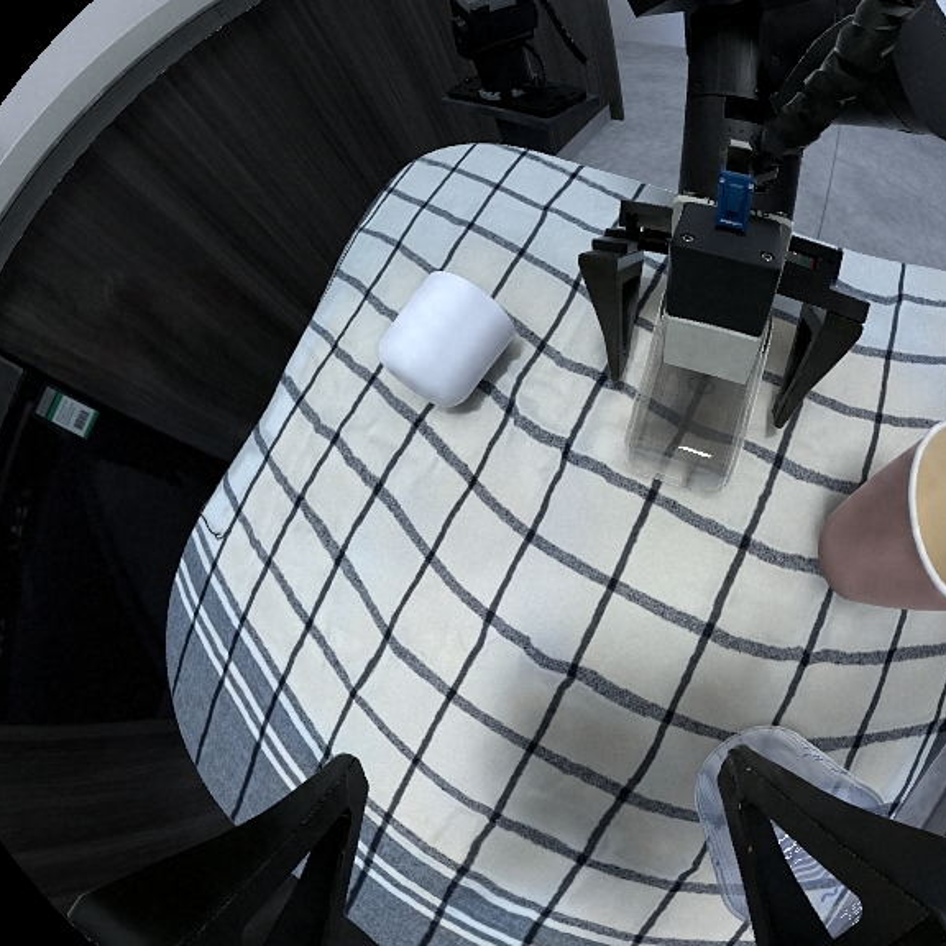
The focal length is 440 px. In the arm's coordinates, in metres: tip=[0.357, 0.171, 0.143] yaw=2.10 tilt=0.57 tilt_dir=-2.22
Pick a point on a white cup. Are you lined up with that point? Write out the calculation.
White cup: pixel (427, 342)
Going straight down, the gripper lands at: (594, 682)
Error right in the picture ≈ -0.079 m
Error up in the picture ≈ 0.183 m
Picture right, in the arm's axes = (cos(yaw), sin(yaw)) = (cos(2.10), sin(2.10)) = (-0.505, 0.863)
Picture up, in the arm's axes = (-sin(yaw), cos(yaw)) = (-0.863, -0.505)
Move = error right × picture right + error up × picture up = -0.079 × (-0.505, 0.863) + 0.183 × (-0.863, -0.505) = (-0.118, -0.161) m
New position = tip + move = (0.357, 0.171) + (-0.118, -0.161) = (0.239, 0.010) m
Distance to move = √((-0.118)² + (-0.161)²) = 0.200 m
Lined up (within 0.02 m)? 0.200 ≥ 0.02, so no
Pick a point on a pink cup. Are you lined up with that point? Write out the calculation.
Pink cup: pixel (890, 569)
Going straight down, the gripper lands at: (594, 682)
Error right in the picture ≈ 0.127 m
Error up in the picture ≈ 0.045 m
Picture right, in the arm's axes = (cos(yaw), sin(yaw)) = (cos(2.10), sin(2.10)) = (-0.505, 0.863)
Picture up, in the arm's axes = (-sin(yaw), cos(yaw)) = (-0.863, -0.505)
Move = error right × picture right + error up × picture up = 0.127 × (-0.505, 0.863) + 0.045 × (-0.863, -0.505) = (-0.103, 0.087) m
New position = tip + move = (0.357, 0.171) + (-0.103, 0.087) = (0.254, 0.258) m
Distance to move = √((-0.103)² + 0.087²) = 0.135 m
Lined up (within 0.02 m)? 0.135 ≥ 0.02, so no
